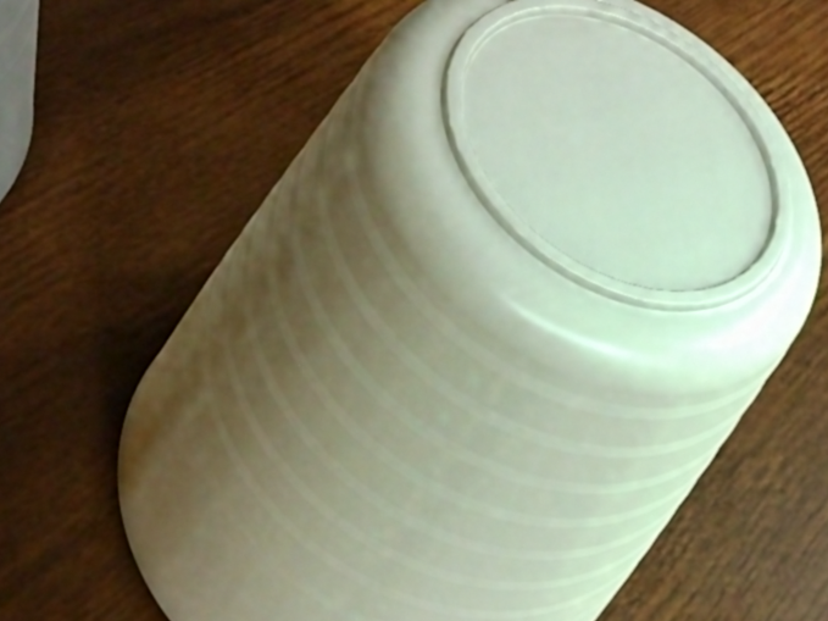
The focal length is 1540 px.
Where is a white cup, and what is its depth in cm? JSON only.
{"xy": [582, 295], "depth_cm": 15.6}
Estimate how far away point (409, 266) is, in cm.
15.6
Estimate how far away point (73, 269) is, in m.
0.231
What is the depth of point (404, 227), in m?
0.155
